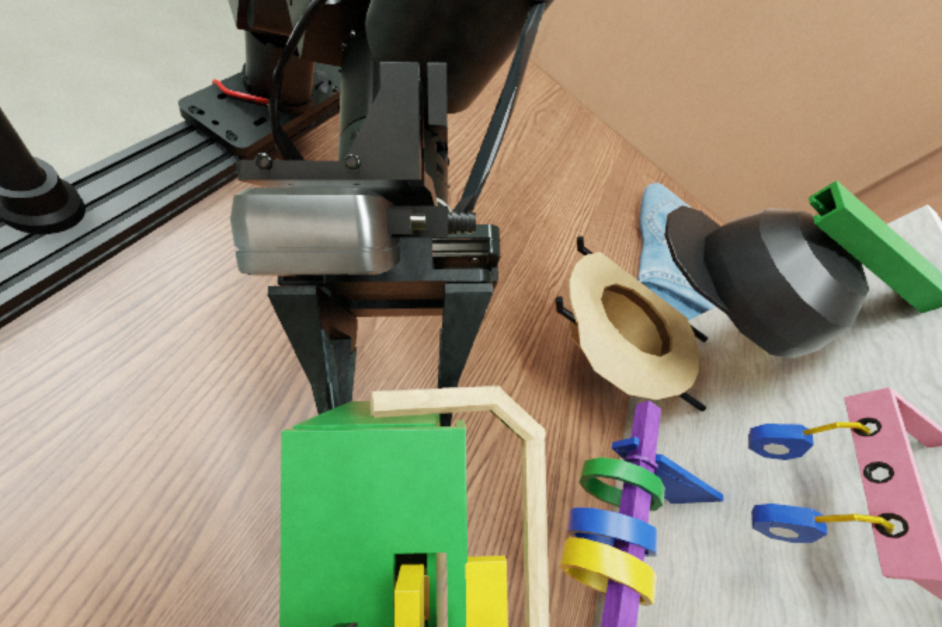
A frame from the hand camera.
the cowboy hat at <605, 303> breadth:
158 mm
3D dist the green box at <371, 493> to the green bangle at <654, 483>:
243 mm
measured depth of the green box at <371, 493>:
118 mm
